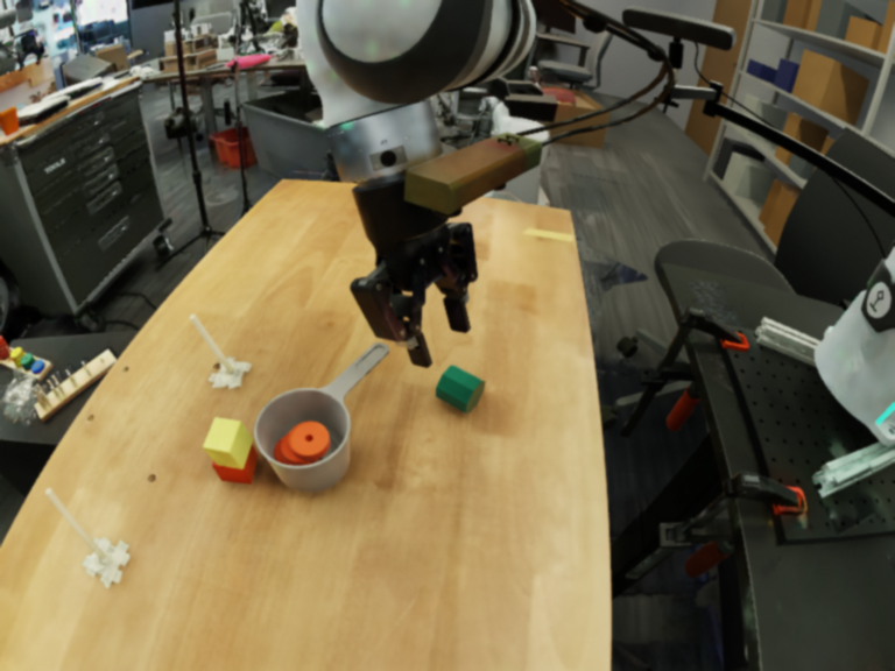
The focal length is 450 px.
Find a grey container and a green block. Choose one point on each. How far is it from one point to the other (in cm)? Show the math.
Grey container: pixel (297, 407), depth ~ 41.4 cm
Green block: pixel (460, 394), depth ~ 45.0 cm
Difference in the image plane ~ 15.7 cm
Depth difference = 45.0 - 41.4 = 3.6 cm
Straight-line distance = sqrt(difference in the image plane**2 + depth difference**2) = sqrt(15.7**2 + 3.6**2) = 16.1 cm
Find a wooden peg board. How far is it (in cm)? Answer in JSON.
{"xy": [90, 373], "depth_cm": 73.2}
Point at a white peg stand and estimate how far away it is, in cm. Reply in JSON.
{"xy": [108, 565], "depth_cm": 29.6}
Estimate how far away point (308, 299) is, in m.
0.591
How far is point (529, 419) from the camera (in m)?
0.471
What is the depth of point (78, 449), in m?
0.380
